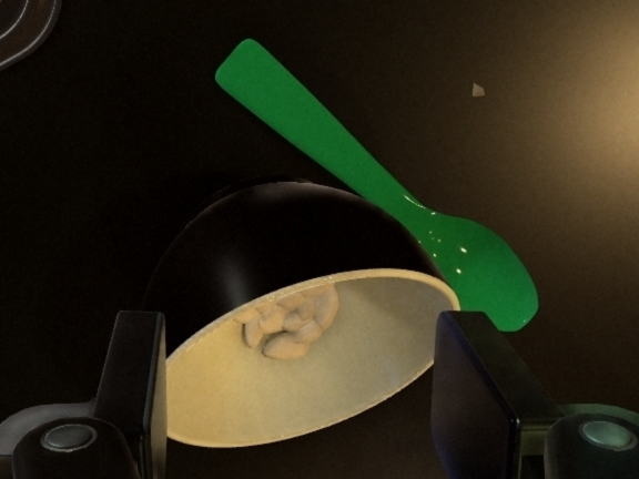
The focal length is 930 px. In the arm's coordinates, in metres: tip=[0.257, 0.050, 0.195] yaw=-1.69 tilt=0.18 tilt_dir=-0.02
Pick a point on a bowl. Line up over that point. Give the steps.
Bowl: at (208, 404)
Spot straight below the gripper: (264, 239)
Offset right in the picture ~ -0.019 m
Offset up in the picture ~ -0.071 m
Picture right, in the arm's axes = (cos(yaw), sin(yaw)) = (cos(-1.69), sin(-1.69)) = (-0.119, -0.993)
Picture up, in the arm's axes = (-sin(yaw), cos(yaw)) = (0.993, -0.119)
Move = offset right * picture right + offset up * picture up = -0.019 * (-0.119, -0.993) + (-0.071) * (0.993, -0.119) = (-0.068, 0.027) m
Goal = tip + move = (0.257, 0.050) + (-0.068, 0.027) = (0.189, 0.077) m
Length of the move = sqrt((-0.068)**2 + 0.027**2) = 0.073 m
Lined up to begin with (within 0.02 m)? 0.073 >= 0.02, so no
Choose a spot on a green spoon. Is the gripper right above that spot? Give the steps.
Green spoon: at (261, 89)
Spot straight below the gripper: (264, 239)
Offset right in the picture ~ 0.001 m
Offset up in the picture ~ 0.047 m
Picture right, in the arm's axes = (cos(yaw), sin(yaw)) = (cos(-1.69), sin(-1.69)) = (-0.119, -0.993)
Picture up, in the arm's axes = (-sin(yaw), cos(yaw)) = (0.993, -0.119)
Move = offset right * picture right + offset up * picture up = 0.001 * (-0.119, -0.993) + 0.047 * (0.993, -0.119) = (0.047, -0.007) m
Goal = tip + move = (0.257, 0.050) + (0.047, -0.007) = (0.304, 0.043) m
Length of the move = sqrt(0.047**2 + (-0.007)**2) = 0.048 m
Lined up (within 0.02 m)? 0.048 >= 0.02, so no
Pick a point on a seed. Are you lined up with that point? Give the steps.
Seed: at (328, 301)
Spot straight below the gripper: (264, 239)
Offset right in the picture ~ 0.027 m
Offset up in the picture ~ -0.034 m
Picture right, in the arm's axes = (cos(yaw), sin(yaw)) = (cos(-1.69), sin(-1.69)) = (-0.119, -0.993)
Picture up, in the arm's axes = (-sin(yaw), cos(yaw)) = (0.993, -0.119)
Move = offset right * picture right + offset up * picture up = 0.027 * (-0.119, -0.993) + (-0.034) * (0.993, -0.119) = (-0.037, -0.023) m
Goal = tip + move = (0.257, 0.050) + (-0.037, -0.023) = (0.220, 0.027) m
Length of the move = sqrt((-0.037)**2 + (-0.023)**2) = 0.044 m
Lined up (within 0.02 m)? 0.044 >= 0.02, so no
